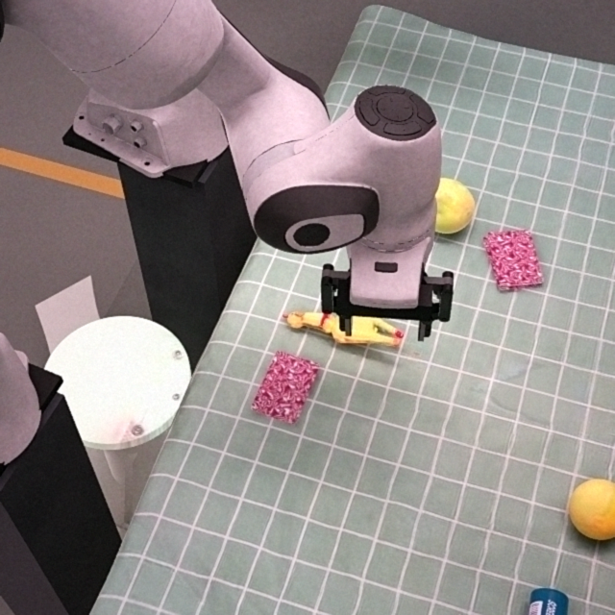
From this vantage point, how far off is the pink patterned rectangle at (x=274, y=395)?
around 1195 millimeters

From the camera, how far is the surface at (x=407, y=444)?
around 1165 millimeters

Which is at a greater distance from the camera, the surface at (x=309, y=555) or the surface at (x=456, y=275)?
the surface at (x=456, y=275)

